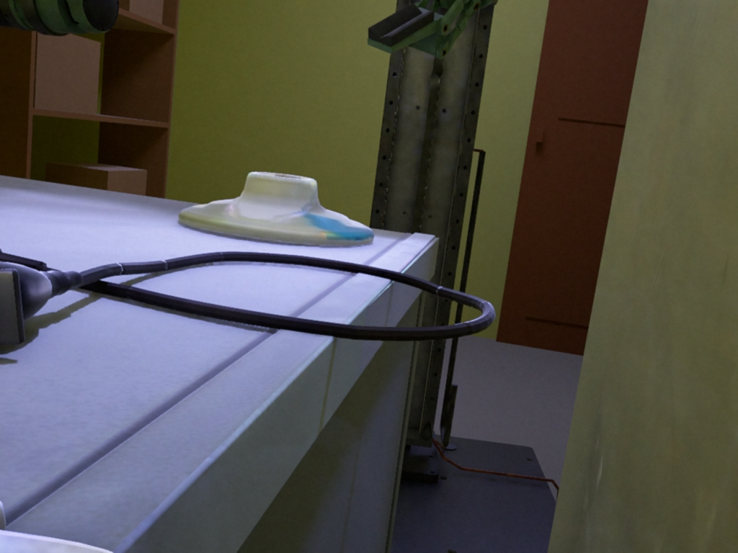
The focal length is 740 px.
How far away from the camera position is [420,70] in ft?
3.648

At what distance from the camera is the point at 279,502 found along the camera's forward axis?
194 millimetres

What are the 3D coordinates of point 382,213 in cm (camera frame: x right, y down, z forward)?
(2.0, -9.4, 111.5)

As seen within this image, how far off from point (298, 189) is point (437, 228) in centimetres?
74.6

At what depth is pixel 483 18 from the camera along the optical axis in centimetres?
106.1

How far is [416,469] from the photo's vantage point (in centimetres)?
115.1

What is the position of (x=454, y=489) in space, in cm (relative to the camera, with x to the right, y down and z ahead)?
(13.0, 32.4, 113.4)

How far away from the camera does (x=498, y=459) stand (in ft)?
4.164

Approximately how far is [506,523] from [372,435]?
2.541ft

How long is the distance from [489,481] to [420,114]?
583mm

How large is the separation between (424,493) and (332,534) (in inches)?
33.97

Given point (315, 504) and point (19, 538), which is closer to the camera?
point (19, 538)

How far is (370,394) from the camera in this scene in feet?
1.052

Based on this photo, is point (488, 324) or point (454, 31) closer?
point (488, 324)

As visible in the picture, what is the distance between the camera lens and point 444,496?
1106 millimetres

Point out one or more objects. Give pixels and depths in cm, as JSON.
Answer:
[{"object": "cream lamp holder", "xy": [290, 204], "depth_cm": 41.6}, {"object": "black power cord", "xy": [29, 289], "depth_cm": 17.2}]

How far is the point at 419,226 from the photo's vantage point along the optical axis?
1121 millimetres

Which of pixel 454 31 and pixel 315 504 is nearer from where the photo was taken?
pixel 315 504
